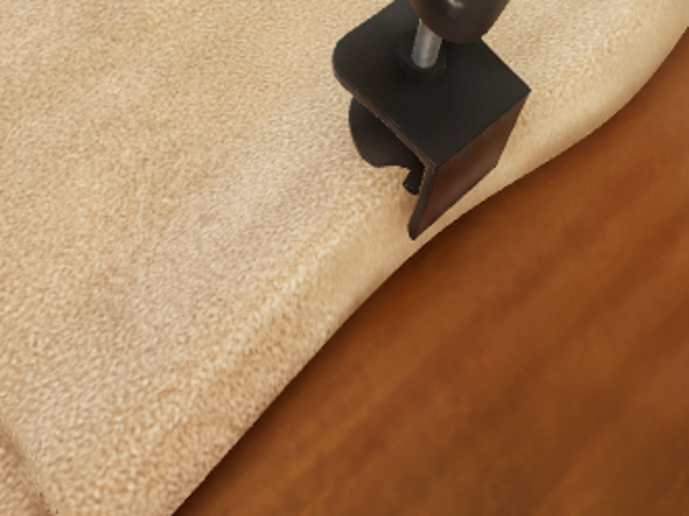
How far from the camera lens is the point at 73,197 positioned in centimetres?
30.3

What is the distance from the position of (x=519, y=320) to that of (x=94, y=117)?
181 mm

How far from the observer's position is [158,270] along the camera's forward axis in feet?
0.934

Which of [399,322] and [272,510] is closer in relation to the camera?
[272,510]

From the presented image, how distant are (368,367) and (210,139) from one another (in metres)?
0.109

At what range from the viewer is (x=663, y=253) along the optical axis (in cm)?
32.1

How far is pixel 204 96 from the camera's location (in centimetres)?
32.8

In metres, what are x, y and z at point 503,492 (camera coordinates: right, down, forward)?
(0.057, 0.084, 0.274)

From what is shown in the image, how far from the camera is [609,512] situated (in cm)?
27.3

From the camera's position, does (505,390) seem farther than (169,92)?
No

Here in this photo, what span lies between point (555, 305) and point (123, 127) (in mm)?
181

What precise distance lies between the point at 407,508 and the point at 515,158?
0.140 metres

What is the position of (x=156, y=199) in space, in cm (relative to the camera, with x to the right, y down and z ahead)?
(-6.8, -2.1, 30.4)

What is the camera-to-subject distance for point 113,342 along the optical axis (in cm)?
26.9

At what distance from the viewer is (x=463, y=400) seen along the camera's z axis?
0.288 metres

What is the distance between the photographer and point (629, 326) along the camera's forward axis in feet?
1.002

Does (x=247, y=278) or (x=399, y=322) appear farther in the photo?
(x=399, y=322)
